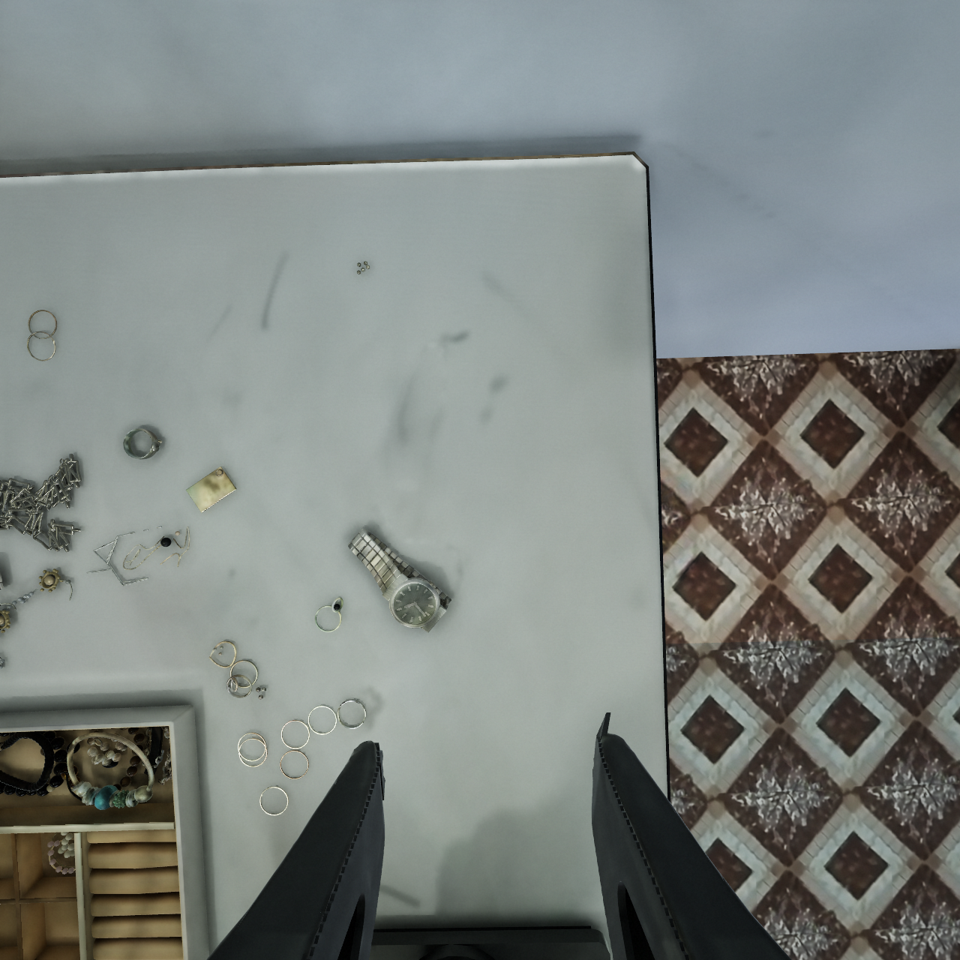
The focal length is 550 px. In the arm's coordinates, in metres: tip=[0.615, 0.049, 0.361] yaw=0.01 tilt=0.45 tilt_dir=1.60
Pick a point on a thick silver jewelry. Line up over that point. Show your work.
Thick silver jewelry: at (69, 470)
Spot straight below the gripper: (489, 547)
Gap right in the image: about -0.285 m
Gap up in the image: about 0.050 m
Image right, in the arm's axes = (cos(yaw), sin(yaw)) = (cos(0.01), sin(0.01)) = (1.000, 0.010)
Image up, in the arm's axes = (-sin(yaw), cos(yaw)) = (-0.010, 1.000)
Move = gap right * image right + gap up * image up = -0.285 * (1.000, 0.010) + 0.050 * (-0.010, 1.000) = (-0.285, 0.047) m
New position = tip + move = (0.615, 0.049) + (-0.285, 0.047) = (0.330, 0.096) m
Length of the move = sqrt((-0.285)^2 + 0.047^2) = 0.289 m
Already lined up (within 0.02 m)? 0.289 >= 0.02, so no
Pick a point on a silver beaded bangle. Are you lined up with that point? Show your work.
Silver beaded bangle: at (131, 797)
Spot straight below the gripper: (489, 547)
Gap right in the image: about -0.232 m
Gap up in the image: about -0.162 m
Image right, in the arm's axes = (cos(yaw), sin(yaw)) = (cos(0.01), sin(0.01)) = (1.000, 0.010)
Image up, in the arm's axes = (-sin(yaw), cos(yaw)) = (-0.010, 1.000)
Move = gap right * image right + gap up * image up = -0.232 * (1.000, 0.010) + (-0.162) * (-0.010, 1.000) = (-0.230, -0.164) m
New position = tip + move = (0.615, 0.049) + (-0.230, -0.164) = (0.385, -0.115) m
Length of the move = sqrt((-0.230)^2 + (-0.164)^2) = 0.282 m
Lined up (within 0.02 m)? 0.282 >= 0.02, so no
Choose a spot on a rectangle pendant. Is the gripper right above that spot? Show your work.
Rectangle pendant: at (203, 501)
Spot straight below the gripper: (489, 547)
Gap right in the image: about -0.194 m
Gap up in the image: about 0.030 m
Image right, in the arm's axes = (cos(yaw), sin(yaw)) = (cos(0.01), sin(0.01)) = (1.000, 0.010)
Image up, in the arm's axes = (-sin(yaw), cos(yaw)) = (-0.010, 1.000)
Move = gap right * image right + gap up * image up = -0.194 * (1.000, 0.010) + 0.030 * (-0.010, 1.000) = (-0.194, 0.028) m
New position = tip + move = (0.615, 0.049) + (-0.194, 0.028) = (0.421, 0.077) m
Length of the move = sqrt((-0.194)^2 + 0.028^2) = 0.196 m
Lined up (within 0.02 m)? 0.196 >= 0.02, so no
